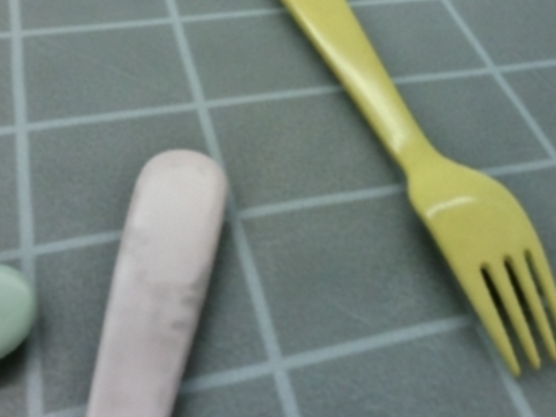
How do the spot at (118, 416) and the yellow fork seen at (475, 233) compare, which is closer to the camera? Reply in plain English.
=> Going with the spot at (118, 416).
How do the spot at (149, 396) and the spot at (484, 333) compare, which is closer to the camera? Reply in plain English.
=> Going with the spot at (149, 396).
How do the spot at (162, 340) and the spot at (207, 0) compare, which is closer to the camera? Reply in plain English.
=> Going with the spot at (162, 340).
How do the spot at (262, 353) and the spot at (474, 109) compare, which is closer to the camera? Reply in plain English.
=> Going with the spot at (262, 353).
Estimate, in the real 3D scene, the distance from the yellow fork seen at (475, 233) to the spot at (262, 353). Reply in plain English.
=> My estimate is 0.055 metres.
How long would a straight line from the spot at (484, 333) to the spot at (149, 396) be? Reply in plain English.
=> Approximately 0.075 metres.
